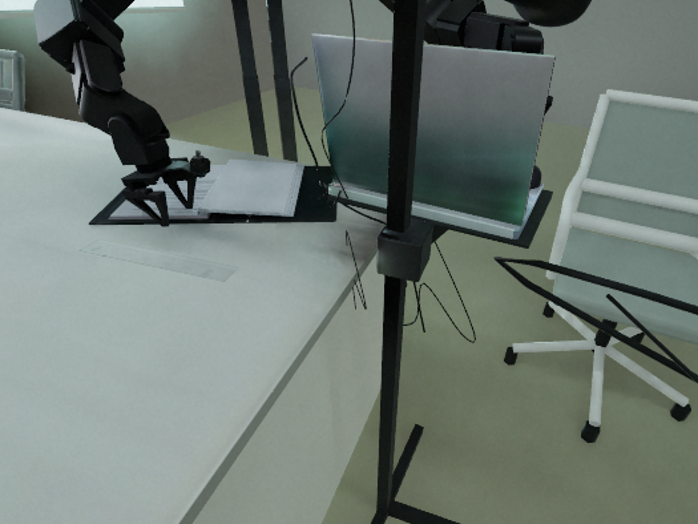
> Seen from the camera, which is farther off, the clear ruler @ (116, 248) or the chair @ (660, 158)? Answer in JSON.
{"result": "chair"}
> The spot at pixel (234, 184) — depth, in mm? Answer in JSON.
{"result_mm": 1028}
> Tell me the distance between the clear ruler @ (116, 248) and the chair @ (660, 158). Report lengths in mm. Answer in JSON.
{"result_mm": 1556}
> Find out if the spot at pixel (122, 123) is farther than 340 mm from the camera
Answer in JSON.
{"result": true}
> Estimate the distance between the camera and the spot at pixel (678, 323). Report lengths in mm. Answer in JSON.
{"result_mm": 965}
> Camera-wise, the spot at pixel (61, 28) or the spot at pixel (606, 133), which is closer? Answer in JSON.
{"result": "spot at pixel (61, 28)"}
